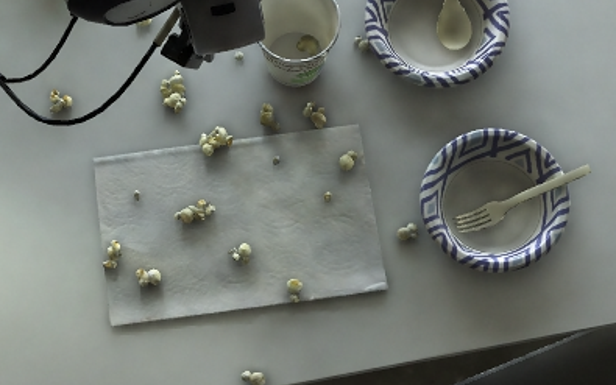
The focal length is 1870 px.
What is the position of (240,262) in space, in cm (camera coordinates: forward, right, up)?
(190.6, -6.8, -7.2)

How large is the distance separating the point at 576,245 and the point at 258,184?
1.091ft

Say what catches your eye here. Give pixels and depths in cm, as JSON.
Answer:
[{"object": "paper cup", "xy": [284, 27], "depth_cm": 195.7}, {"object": "utensil", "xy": [493, 206], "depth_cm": 191.5}, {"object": "paper bowl", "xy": [456, 194], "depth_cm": 193.1}, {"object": "white paper sheet", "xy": [239, 190], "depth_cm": 192.7}]

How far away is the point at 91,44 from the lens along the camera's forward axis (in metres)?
1.970

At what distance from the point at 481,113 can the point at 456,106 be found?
2.7 centimetres

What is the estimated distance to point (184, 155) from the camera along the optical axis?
1.936 m

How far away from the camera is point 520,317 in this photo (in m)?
1.898

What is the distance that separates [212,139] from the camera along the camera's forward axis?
1.932 m

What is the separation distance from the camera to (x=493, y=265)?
1874 millimetres

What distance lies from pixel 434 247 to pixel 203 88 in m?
0.294

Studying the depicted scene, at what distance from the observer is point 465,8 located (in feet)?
6.523

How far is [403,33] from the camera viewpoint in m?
1.979

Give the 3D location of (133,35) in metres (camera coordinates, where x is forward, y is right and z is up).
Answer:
(1.974, -0.184, 0.166)

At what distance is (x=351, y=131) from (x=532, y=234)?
21.5 cm

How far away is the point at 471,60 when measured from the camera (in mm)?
1961
